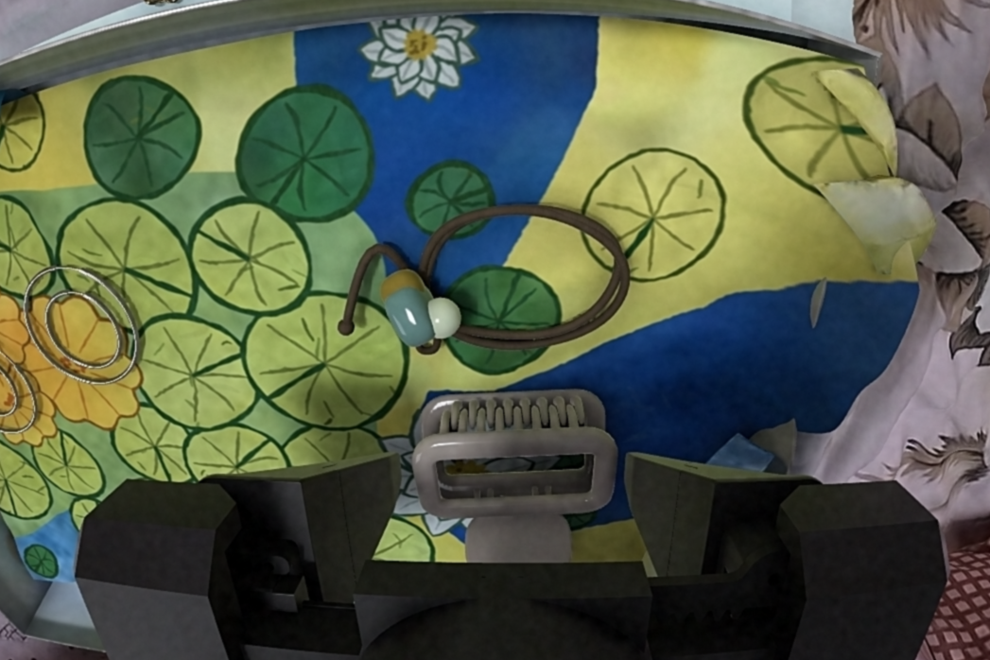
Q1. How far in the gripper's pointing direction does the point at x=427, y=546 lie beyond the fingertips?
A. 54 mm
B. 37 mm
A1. B

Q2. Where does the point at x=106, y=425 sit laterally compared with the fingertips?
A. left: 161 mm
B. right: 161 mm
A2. A

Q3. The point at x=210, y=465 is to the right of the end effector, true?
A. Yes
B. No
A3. B

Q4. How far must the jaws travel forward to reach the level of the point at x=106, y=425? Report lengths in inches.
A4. 0.4 in

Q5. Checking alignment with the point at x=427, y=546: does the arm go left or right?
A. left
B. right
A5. A

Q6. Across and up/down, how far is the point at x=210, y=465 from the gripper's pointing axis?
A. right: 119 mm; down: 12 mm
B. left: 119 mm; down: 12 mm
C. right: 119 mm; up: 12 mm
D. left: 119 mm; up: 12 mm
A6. B

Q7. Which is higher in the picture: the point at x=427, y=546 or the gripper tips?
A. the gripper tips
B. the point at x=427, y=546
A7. A

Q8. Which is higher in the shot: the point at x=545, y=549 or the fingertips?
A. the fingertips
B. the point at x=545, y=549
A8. A

